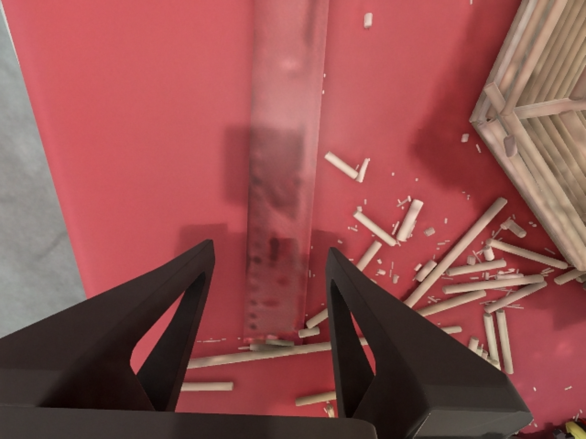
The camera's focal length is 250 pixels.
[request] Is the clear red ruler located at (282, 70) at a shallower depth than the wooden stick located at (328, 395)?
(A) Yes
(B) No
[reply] (A) Yes
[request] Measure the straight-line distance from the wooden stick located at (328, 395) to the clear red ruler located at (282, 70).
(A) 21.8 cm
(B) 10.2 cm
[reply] (A) 21.8 cm
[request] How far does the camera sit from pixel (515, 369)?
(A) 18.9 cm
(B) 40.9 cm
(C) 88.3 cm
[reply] (A) 18.9 cm
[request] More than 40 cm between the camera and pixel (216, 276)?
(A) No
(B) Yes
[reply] (A) No
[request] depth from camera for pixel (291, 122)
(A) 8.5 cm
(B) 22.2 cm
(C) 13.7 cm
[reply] (C) 13.7 cm
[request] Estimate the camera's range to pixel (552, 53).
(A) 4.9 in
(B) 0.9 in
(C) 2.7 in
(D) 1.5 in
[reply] (A) 4.9 in
